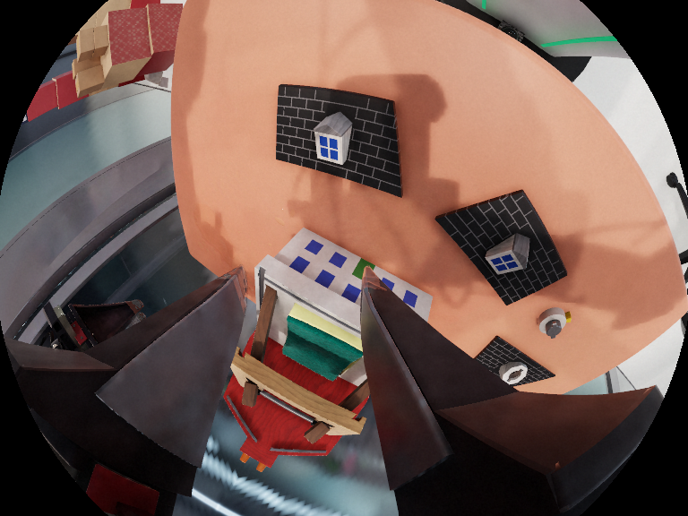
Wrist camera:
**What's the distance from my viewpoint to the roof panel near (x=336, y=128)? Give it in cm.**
14.8

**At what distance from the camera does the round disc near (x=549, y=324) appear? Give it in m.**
0.170

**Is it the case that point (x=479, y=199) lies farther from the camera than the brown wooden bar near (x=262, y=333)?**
nope

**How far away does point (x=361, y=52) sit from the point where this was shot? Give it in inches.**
4.8

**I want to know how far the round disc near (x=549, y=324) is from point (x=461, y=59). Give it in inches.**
9.4

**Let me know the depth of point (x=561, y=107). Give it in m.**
0.087

